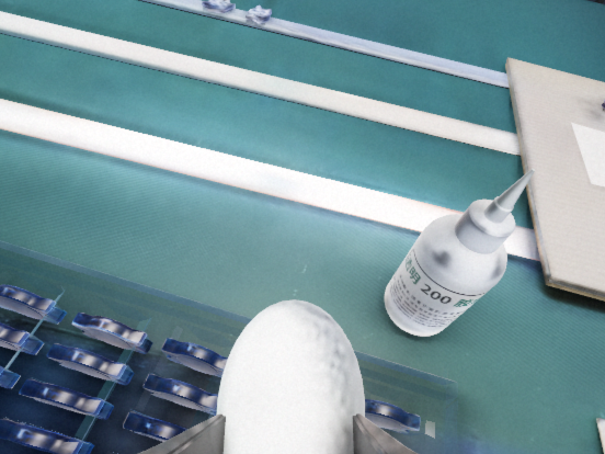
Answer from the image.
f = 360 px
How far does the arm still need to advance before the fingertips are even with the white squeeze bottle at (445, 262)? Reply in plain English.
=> Projected onto the approach axis, the distance from the fingertips to the white squeeze bottle at (445, 262) comes to 10.9 centimeters.
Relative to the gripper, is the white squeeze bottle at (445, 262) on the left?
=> no
